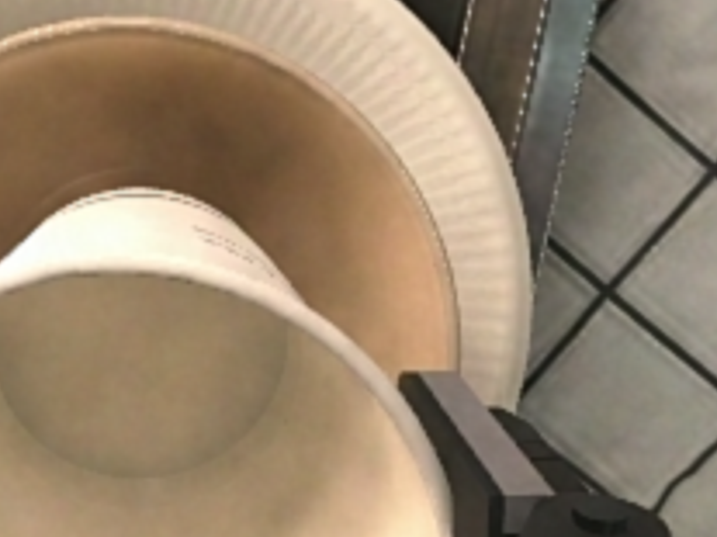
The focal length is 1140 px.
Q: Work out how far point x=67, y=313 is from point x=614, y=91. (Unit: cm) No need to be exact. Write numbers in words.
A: fourteen centimetres
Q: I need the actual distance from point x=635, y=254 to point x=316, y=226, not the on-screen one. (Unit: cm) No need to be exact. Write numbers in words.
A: nine centimetres
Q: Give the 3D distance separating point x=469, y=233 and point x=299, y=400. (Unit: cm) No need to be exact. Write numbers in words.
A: seven centimetres
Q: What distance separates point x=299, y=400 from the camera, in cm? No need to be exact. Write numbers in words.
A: twenty centimetres
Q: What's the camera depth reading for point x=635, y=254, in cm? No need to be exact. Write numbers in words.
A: twenty-nine centimetres
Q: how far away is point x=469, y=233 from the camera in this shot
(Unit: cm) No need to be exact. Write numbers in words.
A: twenty-five centimetres
